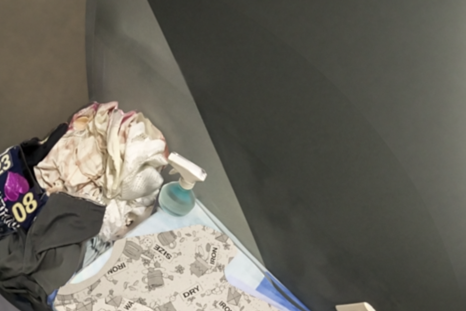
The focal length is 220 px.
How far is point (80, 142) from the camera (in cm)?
59.7
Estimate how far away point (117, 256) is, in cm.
47.4
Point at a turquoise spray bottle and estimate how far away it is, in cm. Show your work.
Location: (180, 203)
Edges: (160, 190), (192, 208)
Span in pixels = √((192 - 160)² + (208 - 190)²) = 37 px
Actual span ≈ 9.1 cm
Depth = focal length · actual span / span in pixels = 220 · 9.1 / 37 = 54.1 cm
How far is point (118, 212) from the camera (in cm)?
60.6
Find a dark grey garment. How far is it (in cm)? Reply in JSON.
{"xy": [31, 287], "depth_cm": 38.1}
